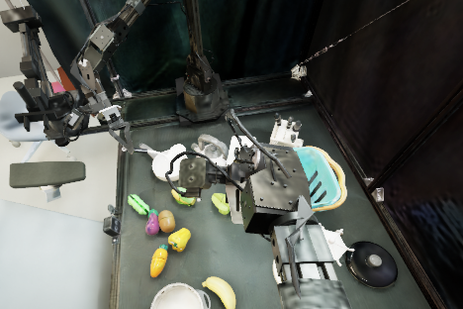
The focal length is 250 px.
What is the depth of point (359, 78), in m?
0.721
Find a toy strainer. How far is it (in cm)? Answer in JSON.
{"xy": [178, 146], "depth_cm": 73.0}
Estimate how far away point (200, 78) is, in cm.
83.9
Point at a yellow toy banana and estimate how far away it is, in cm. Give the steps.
Position in the image: (227, 290)
Edges: (208, 278), (235, 304)
Size in the image = √((235 − 208)² + (304 − 278)²) = 37 px
Physical size ≈ 8.4 cm
Distance from the camera = focal length × physical size / size in the image = 250 × 8.4 / 37 = 56.8 cm
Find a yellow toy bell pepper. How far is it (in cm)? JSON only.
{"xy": [181, 236], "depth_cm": 65.4}
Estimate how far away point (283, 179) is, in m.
0.259
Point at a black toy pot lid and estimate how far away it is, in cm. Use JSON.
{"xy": [367, 255], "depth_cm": 62.3}
